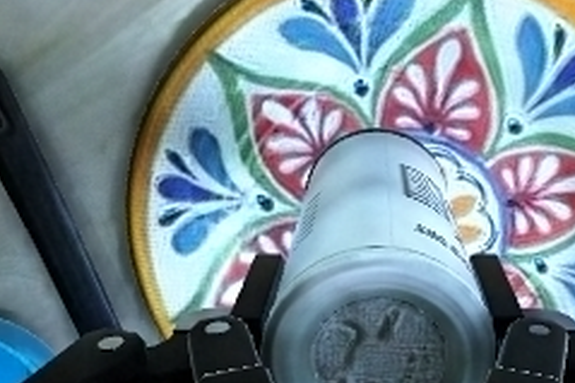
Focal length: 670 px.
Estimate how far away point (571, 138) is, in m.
0.32
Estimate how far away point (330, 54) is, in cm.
30.3
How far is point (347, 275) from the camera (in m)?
0.14
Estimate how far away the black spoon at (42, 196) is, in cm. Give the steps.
True size ≈ 2.3 cm
Edges: (16, 210), (59, 188)
Size in the image = √((59 − 16)² + (210 − 188)²) = 48 px
Distance from the camera = focal length × true size / size in the image = 670 × 2.3 / 48 = 32.1 cm
